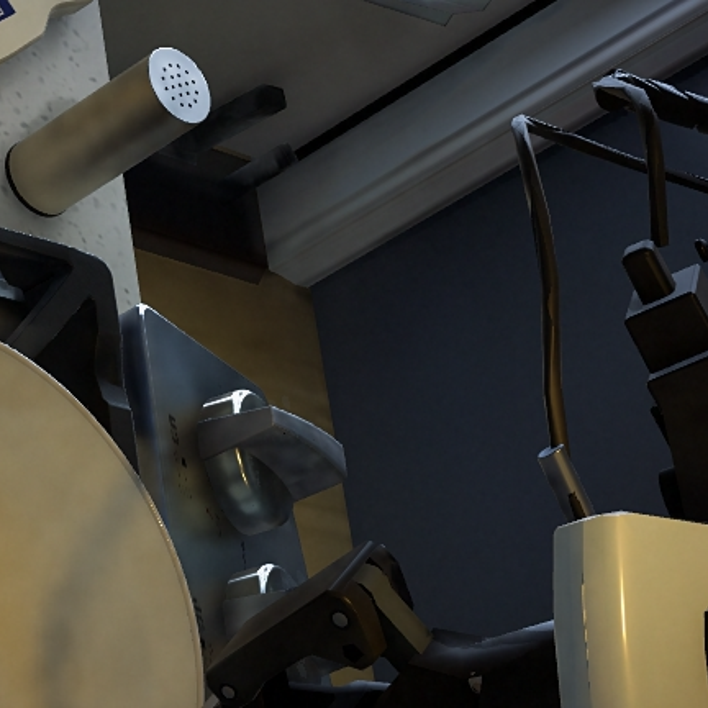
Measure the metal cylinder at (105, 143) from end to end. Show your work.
Real size ≈ 8.4 cm
Edges: (19, 201), (204, 77)
Apparent size = √((204 − 19)² + (201 − 77)²) = 223 px
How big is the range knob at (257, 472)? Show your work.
Real size ≈ 4.6 cm
Edges: (231, 524), (289, 413)
Apparent size = √((289 − 231)² + (524 − 413)²) = 125 px
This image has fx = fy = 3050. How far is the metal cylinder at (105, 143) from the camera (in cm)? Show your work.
Depth = focal length × real size ÷ apparent size = 3050 × 8.4 ÷ 223 = 114.9 cm
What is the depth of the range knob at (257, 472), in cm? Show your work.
Depth = focal length × real size ÷ apparent size = 3050 × 4.6 ÷ 125 = 112.2 cm
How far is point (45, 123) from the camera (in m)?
1.142
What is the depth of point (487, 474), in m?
2.526
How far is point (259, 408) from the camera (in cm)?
108.4
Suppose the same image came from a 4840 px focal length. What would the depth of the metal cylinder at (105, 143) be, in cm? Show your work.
Depth = focal length × real size ÷ apparent size = 4840 × 8.4 ÷ 223 = 182.3 cm
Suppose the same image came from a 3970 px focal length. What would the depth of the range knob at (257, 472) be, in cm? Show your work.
Depth = focal length × real size ÷ apparent size = 3970 × 4.6 ÷ 125 = 146.1 cm
